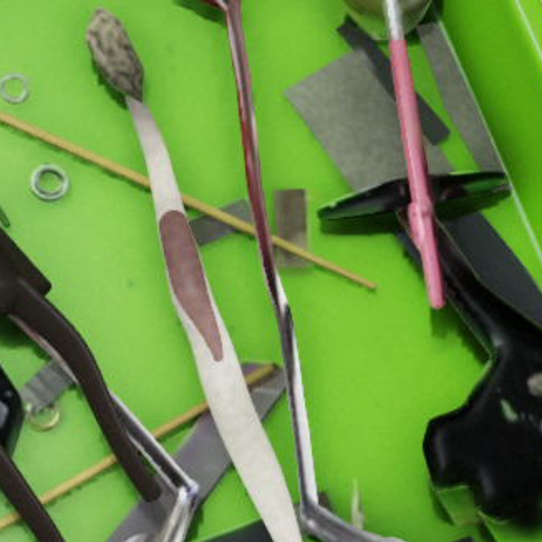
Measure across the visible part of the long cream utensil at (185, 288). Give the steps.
Physical size ≈ 1.3 cm
Opposite edges: (170, 294), (208, 281)
Apparent size = √((208 − 170)² + (294 − 281)²) = 40 px
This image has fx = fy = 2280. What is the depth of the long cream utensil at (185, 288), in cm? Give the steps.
Distance = focal length × physical size ÷ apparent size = 2280 × 1.3 ÷ 40 = 74.1 cm
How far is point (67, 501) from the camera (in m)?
0.694
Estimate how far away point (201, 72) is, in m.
0.734
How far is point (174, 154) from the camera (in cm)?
72.6
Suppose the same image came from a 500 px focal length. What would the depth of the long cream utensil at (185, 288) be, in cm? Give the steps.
Distance = focal length × physical size ÷ apparent size = 500 × 1.3 ÷ 40 = 16.2 cm
